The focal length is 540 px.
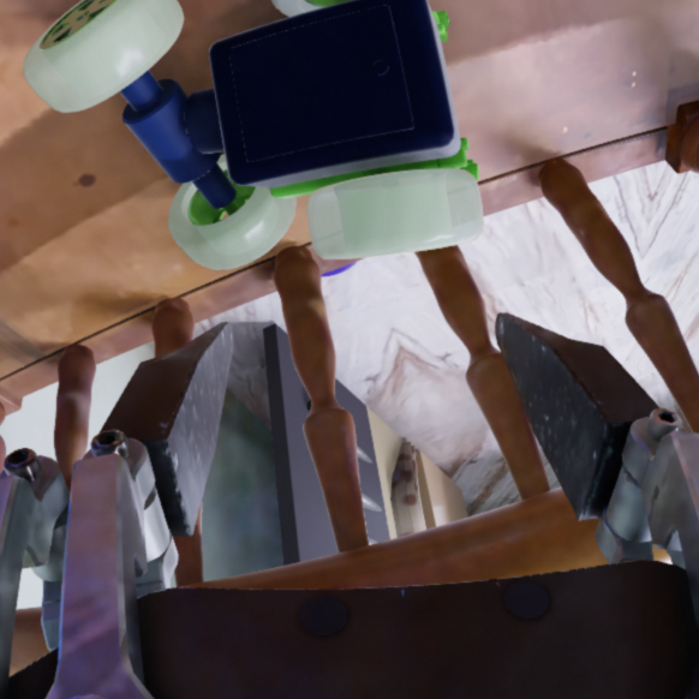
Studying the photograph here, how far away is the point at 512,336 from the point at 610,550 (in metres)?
0.057

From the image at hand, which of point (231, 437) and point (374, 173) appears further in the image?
point (231, 437)

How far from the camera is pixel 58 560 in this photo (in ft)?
0.214

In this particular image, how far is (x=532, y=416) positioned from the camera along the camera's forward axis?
10.9 cm

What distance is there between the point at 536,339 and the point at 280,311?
97.8cm

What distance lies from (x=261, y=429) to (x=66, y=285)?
1.074 m

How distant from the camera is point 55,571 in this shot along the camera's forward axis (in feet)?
0.215

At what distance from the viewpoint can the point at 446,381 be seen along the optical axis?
139.7 cm

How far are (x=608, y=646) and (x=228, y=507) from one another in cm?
111.8

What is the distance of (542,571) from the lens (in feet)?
0.705

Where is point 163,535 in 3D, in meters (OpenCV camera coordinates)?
(-0.027, 0.028, 0.073)

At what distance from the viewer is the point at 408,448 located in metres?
1.585

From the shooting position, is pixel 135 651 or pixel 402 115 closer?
pixel 135 651

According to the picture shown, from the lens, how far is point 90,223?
1.054 ft

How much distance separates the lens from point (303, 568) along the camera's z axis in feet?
0.832

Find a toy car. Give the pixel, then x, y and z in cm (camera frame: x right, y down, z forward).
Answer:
[309, 112], at (-1.5, -9.5, 20.2)

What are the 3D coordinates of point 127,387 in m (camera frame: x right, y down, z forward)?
(-0.039, 0.006, 0.089)

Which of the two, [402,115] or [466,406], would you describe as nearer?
[402,115]
